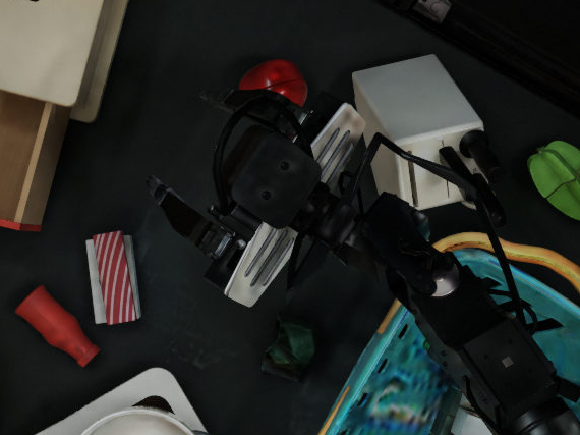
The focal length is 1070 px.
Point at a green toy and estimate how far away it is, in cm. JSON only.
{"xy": [559, 180], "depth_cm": 91.7}
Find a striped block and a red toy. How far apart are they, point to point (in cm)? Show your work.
Striped block: at (116, 287), depth ≈ 88.4 cm
Red toy: at (71, 333), depth ≈ 88.6 cm
Difference across the image ≈ 5.4 cm
Depth difference = 88.6 − 88.4 = 0.2 cm
Distance = √(difference across the image² + depth difference²) = √(5.4² + 0.2²) = 5.4 cm
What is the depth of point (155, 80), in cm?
92.9
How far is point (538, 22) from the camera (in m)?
0.86
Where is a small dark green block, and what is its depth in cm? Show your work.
Position in the image: (289, 331)
Edge pixels: (282, 376), (300, 318)
Size in the image = √((300 − 282)² + (376 − 318)²) = 61 px
Physical size ≈ 5.3 cm
Distance from the camera = focal length × physical size ÷ size in the image = 1070 × 5.3 ÷ 61 = 93.0 cm
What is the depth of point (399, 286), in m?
0.70
